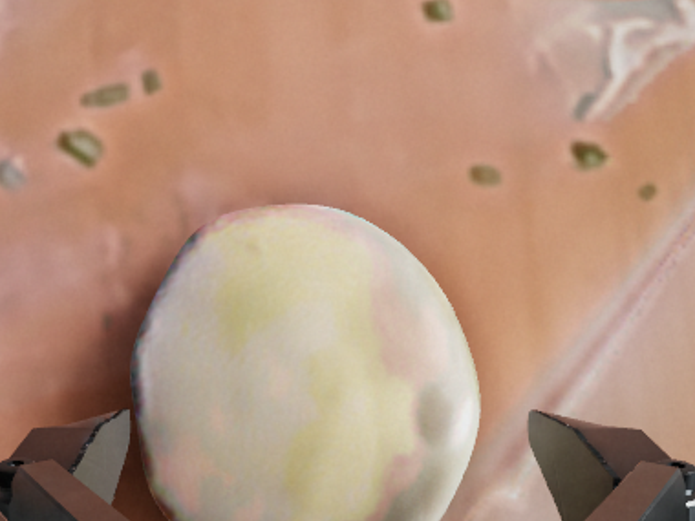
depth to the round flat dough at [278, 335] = 0.236 m.
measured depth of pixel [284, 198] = 0.268 m.
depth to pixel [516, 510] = 0.260 m.
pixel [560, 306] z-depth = 0.268 m.
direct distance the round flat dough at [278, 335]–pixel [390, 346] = 0.026 m.
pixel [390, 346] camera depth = 0.239 m.
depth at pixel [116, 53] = 0.271 m.
